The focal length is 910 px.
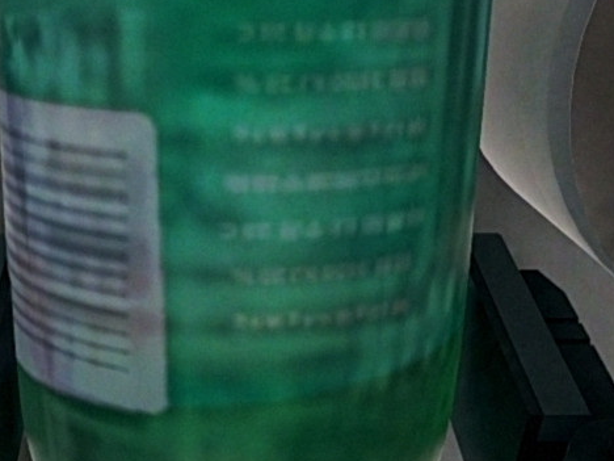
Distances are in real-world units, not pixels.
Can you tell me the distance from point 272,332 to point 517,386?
28 millimetres

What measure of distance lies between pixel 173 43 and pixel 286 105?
0.013 meters

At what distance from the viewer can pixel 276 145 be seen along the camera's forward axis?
0.298 feet

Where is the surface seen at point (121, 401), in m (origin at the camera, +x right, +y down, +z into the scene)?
(-0.021, 0.019, 0.101)

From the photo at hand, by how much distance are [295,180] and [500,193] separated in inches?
3.31

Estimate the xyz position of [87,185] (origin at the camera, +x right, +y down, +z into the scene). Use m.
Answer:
(-0.023, -0.005, 0.095)

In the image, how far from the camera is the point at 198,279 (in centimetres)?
9.4

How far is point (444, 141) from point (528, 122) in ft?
0.063

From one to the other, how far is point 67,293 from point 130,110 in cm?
2.3

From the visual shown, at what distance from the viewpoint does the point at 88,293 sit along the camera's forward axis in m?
0.098

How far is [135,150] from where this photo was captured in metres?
0.091

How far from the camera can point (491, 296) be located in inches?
4.63

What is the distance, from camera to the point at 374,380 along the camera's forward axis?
0.103m

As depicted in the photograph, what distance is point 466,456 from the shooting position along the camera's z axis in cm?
12.2

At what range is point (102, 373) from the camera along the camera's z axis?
0.100 m

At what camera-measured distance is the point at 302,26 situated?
0.088 metres

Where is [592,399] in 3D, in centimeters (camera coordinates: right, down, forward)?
(3.2, 1.9, 10.9)

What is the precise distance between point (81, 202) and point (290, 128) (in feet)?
0.079
